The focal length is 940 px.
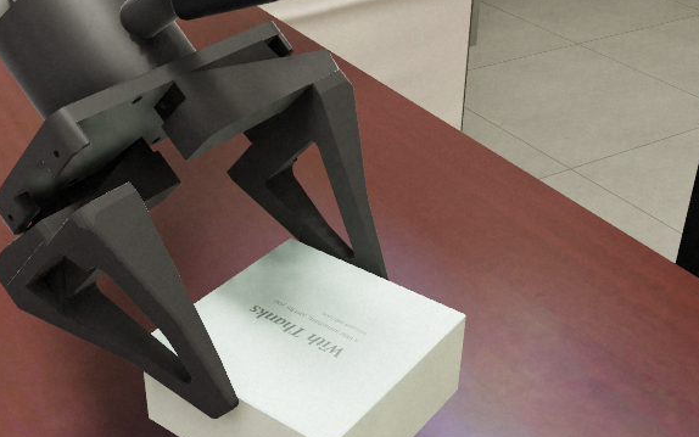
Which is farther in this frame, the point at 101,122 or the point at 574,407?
the point at 574,407

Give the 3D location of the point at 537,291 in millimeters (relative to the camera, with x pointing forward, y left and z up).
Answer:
(512, -102, -40)

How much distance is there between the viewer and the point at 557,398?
0.439 meters

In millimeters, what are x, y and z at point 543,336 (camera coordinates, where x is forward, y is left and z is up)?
(479, -98, -60)

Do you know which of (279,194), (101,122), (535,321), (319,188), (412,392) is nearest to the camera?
(101,122)

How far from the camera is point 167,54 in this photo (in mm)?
309

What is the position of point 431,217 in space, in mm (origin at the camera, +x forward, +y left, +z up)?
(577, -50, 1)

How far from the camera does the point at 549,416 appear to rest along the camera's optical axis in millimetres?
429

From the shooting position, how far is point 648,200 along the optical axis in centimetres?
209.3

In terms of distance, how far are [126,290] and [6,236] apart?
305mm

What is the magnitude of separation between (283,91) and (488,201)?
29.5cm

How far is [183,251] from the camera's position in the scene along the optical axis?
540 millimetres

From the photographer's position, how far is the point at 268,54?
1.088 feet

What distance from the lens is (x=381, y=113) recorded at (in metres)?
0.704

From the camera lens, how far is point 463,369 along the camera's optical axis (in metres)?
0.456

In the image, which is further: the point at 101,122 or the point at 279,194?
the point at 279,194

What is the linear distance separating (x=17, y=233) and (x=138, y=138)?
55mm

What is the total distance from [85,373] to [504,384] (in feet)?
0.652

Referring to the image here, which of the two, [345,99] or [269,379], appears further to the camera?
[345,99]

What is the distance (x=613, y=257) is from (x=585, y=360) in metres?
0.099

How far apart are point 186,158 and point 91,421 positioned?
168mm

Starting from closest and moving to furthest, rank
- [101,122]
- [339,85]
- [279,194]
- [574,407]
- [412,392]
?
[101,122]
[412,392]
[339,85]
[279,194]
[574,407]

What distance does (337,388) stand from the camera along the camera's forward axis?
0.976ft
